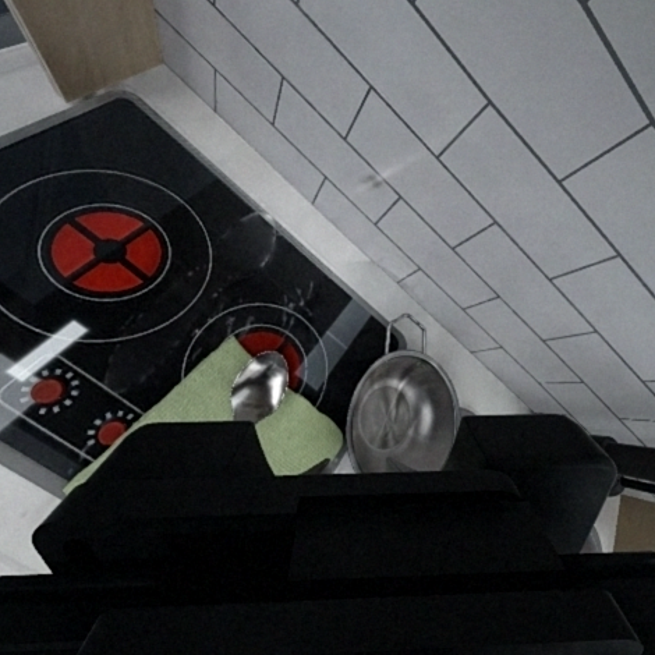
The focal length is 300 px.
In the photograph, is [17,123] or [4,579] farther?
[17,123]

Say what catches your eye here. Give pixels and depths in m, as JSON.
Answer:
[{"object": "spoon", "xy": [264, 395], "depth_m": 0.202}]

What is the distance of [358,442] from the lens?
0.215 m

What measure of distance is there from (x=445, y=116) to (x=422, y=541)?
6.61 inches

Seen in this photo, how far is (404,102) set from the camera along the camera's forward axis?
139 millimetres

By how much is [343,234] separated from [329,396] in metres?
0.134

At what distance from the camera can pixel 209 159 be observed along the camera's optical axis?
0.751 feet

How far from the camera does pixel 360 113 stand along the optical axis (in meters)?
0.160

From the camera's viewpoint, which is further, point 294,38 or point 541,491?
point 294,38

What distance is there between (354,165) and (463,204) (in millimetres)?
76

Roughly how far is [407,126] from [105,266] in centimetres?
19.0

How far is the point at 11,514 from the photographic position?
17.0 cm

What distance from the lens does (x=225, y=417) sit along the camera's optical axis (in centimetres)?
19.4

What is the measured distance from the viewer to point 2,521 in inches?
6.63

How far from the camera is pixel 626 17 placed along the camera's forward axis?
7.6 centimetres

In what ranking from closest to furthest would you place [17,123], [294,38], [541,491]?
[541,491]
[294,38]
[17,123]

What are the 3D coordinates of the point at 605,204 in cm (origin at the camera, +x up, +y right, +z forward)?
(5.7, 12.9, 11.5)

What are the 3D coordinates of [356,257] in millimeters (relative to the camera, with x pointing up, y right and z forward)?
(62, 30, 252)
